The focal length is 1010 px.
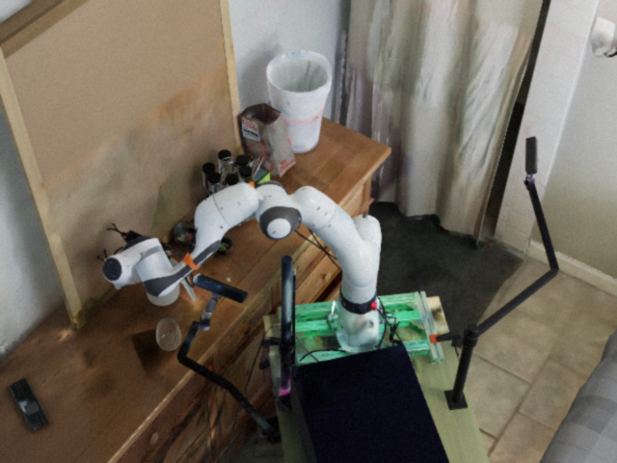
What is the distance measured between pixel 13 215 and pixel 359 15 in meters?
1.768

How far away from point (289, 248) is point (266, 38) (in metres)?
0.832

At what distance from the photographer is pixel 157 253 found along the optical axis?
2.918 metres

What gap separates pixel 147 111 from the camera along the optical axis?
307.7 centimetres

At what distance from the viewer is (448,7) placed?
380.3 centimetres

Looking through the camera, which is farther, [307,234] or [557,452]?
[307,234]

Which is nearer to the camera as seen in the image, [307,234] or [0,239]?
[0,239]

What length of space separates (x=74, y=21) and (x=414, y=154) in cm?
203.1

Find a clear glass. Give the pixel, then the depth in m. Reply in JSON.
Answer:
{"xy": [169, 329], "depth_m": 3.197}

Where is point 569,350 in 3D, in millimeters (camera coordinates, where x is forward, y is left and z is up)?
(4287, -1112, -508)

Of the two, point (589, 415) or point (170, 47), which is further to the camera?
point (589, 415)

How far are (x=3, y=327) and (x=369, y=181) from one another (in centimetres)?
151.1

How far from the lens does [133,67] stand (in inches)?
115.64

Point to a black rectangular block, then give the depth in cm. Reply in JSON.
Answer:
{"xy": [22, 389], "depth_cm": 304.8}

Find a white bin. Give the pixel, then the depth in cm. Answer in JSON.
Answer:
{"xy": [294, 75], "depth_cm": 372.3}

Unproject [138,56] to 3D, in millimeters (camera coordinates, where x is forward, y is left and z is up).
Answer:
(2937, 497, 511)

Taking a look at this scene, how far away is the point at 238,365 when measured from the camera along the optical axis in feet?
11.778

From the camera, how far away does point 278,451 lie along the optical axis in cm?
393.9

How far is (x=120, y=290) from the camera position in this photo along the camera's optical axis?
10.929 feet

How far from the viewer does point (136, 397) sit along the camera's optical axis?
305.8cm

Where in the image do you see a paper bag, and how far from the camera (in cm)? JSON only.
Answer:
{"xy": [275, 144], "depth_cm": 357.0}
